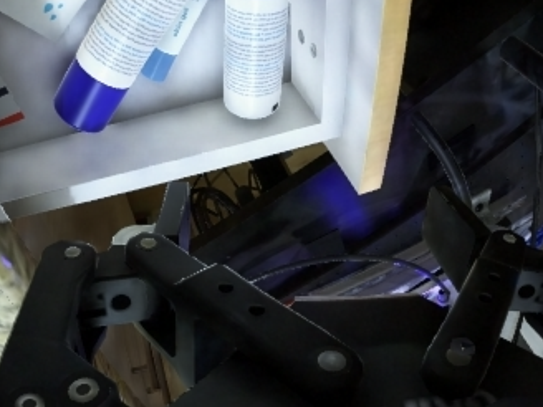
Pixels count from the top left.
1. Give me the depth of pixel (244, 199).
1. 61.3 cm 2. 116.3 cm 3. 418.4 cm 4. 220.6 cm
1
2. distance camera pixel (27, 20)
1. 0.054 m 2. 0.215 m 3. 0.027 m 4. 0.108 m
2
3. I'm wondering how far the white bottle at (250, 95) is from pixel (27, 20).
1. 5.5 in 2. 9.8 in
1
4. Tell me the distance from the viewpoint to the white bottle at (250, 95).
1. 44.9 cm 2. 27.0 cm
2
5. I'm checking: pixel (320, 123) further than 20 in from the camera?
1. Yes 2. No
2
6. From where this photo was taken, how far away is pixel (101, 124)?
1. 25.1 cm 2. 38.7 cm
1
